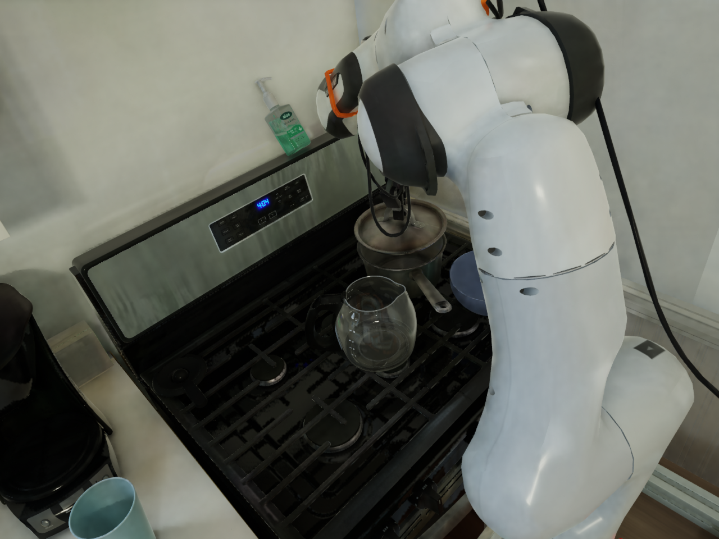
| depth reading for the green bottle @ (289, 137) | 1154 mm. |
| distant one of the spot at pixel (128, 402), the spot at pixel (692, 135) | The spot at pixel (128, 402). |
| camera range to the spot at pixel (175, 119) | 1063 mm. |
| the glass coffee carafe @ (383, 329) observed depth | 895 mm. |
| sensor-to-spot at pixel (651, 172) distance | 936 mm. |
